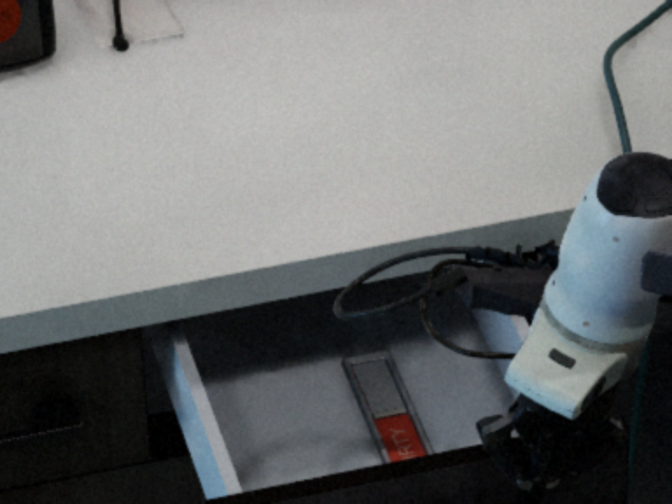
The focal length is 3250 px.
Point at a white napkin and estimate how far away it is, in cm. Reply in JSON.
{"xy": [151, 18], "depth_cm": 311.0}
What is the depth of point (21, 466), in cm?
289.6
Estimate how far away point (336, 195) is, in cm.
288.4
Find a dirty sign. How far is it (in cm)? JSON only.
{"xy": [385, 391], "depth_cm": 291.1}
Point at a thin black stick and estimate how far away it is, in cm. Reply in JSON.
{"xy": [121, 41], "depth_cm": 307.3}
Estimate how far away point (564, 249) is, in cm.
247.9
